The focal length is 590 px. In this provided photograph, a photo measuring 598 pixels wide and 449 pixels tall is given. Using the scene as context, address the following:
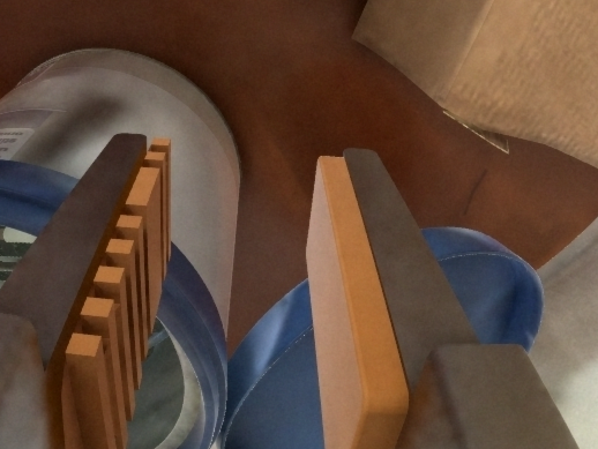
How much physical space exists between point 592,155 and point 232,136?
0.549 feet

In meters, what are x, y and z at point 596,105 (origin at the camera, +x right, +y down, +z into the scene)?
(0.100, -0.038, 0.177)

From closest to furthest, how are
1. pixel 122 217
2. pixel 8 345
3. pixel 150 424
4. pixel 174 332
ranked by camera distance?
pixel 8 345 → pixel 122 217 → pixel 174 332 → pixel 150 424

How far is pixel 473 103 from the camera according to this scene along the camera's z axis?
0.17 m

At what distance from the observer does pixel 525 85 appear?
0.567 ft

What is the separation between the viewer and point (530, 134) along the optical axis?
18.1cm

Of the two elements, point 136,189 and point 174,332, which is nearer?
point 136,189

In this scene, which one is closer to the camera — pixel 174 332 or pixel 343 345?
pixel 343 345

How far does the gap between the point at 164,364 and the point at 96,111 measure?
118mm

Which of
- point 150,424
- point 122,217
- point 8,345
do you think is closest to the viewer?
point 8,345

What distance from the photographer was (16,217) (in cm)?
12.9

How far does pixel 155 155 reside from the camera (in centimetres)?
6.2

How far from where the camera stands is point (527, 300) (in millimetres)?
229

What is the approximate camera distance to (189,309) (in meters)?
0.15

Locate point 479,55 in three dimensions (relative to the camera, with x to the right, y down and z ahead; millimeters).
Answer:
(54, -49, 165)

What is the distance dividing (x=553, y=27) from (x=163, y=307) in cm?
14.0

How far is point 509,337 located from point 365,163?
20.8 centimetres

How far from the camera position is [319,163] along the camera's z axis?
6.8cm

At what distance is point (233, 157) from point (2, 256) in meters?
0.12

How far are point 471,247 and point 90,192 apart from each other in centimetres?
14.7

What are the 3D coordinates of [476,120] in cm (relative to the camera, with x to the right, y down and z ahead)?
(5.6, -3.2, 17.7)

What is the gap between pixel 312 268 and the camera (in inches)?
2.68

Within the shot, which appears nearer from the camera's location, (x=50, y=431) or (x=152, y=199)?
(x=50, y=431)
